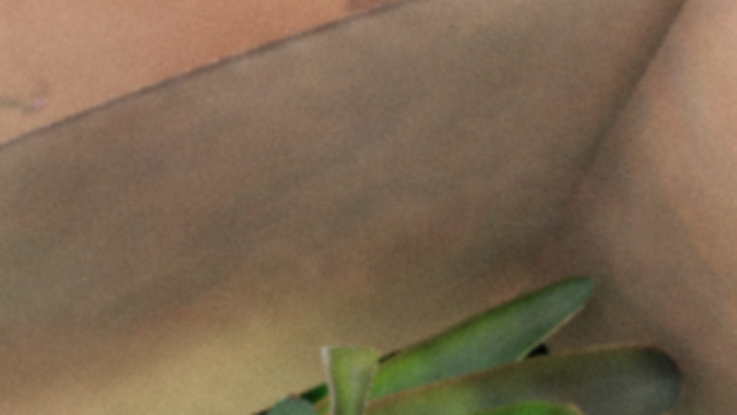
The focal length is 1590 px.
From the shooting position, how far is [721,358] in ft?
0.771

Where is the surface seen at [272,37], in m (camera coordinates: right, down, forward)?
(-0.011, -0.020, 0.184)

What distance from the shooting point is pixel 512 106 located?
22.2cm

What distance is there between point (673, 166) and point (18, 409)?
101 mm

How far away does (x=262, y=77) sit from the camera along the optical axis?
0.620ft

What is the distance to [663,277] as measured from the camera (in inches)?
9.52

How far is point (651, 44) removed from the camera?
0.727 feet

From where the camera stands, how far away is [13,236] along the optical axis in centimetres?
19.2

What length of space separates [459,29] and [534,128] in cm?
3.6

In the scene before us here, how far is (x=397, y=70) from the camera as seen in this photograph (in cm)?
20.1

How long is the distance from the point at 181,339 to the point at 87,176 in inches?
2.11

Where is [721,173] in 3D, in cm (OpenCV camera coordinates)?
(4.8, -0.5, 21.9)

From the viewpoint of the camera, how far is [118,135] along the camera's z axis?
18.5cm

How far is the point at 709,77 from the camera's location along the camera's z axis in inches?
8.45

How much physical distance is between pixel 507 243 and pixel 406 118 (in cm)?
5.7

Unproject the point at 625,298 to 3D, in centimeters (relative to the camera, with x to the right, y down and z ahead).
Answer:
(4.1, 1.5, 25.5)

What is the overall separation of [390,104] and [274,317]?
5.2 cm
